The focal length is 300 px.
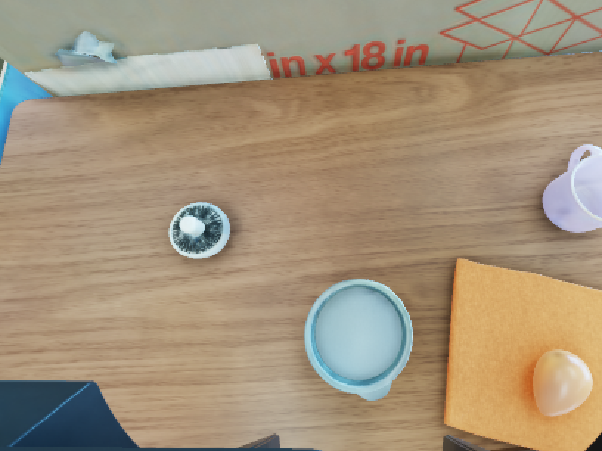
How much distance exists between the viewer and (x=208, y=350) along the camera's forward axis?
0.249 metres

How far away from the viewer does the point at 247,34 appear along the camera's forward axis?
0.257 m

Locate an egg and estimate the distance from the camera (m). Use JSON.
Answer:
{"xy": [565, 375], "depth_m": 0.158}

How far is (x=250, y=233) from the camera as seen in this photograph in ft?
0.871

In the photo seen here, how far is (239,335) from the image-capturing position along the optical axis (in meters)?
0.247

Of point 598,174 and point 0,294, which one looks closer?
point 598,174

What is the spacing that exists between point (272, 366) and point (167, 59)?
0.901 ft

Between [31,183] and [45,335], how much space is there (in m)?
0.136

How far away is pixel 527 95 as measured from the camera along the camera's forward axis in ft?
0.792

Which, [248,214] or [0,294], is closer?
[248,214]

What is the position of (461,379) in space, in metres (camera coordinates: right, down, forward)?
(0.119, 0.112, 0.196)

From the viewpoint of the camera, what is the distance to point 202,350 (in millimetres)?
250

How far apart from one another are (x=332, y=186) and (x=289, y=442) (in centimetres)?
19.9

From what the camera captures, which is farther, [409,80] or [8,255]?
[8,255]

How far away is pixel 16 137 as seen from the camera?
0.336 meters

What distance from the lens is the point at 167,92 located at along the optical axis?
1.044 feet

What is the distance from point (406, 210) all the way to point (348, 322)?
111 millimetres

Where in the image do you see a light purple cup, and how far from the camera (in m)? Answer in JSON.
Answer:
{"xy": [601, 187], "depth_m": 0.196}

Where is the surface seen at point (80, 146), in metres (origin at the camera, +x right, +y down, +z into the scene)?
(-0.194, -0.074, 0.321)
